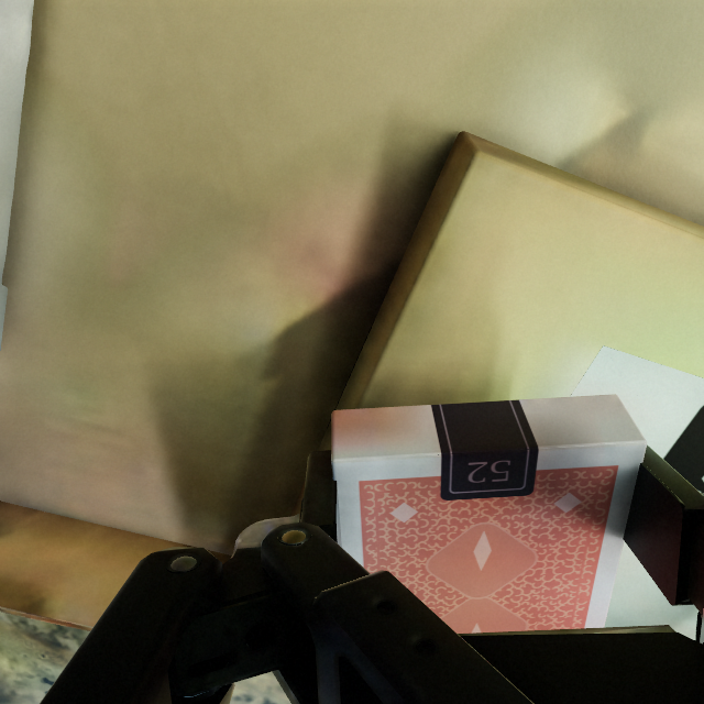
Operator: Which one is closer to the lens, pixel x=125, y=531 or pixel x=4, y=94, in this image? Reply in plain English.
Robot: Between pixel x=125, y=531 and pixel x=4, y=94, the lens is nearest to pixel x=4, y=94.
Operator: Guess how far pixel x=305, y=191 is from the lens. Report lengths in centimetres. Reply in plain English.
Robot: From the lens, pixel x=305, y=191 is about 18.3 centimeters away.
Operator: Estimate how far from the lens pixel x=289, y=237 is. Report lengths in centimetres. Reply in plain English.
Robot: In this image, the depth of pixel x=289, y=237 is roughly 18.9 centimeters.
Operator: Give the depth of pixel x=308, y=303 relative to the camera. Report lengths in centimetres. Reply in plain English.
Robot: The distance between the lens and pixel x=308, y=303 is 19.9 centimeters.
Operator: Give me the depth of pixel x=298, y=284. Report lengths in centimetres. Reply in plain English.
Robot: The depth of pixel x=298, y=284 is 19.6 centimeters.
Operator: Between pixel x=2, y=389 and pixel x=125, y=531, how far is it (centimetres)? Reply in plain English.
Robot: The direct distance between pixel x=125, y=531 and pixel x=2, y=389 works out to 6.7 centimeters.
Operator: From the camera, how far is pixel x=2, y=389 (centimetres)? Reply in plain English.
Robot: The camera's distance to pixel x=2, y=389 comes out to 21.3 centimeters.
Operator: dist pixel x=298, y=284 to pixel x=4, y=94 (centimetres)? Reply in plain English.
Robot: The 3D distance between pixel x=298, y=284 and pixel x=4, y=94 comes to 8.6 centimeters.
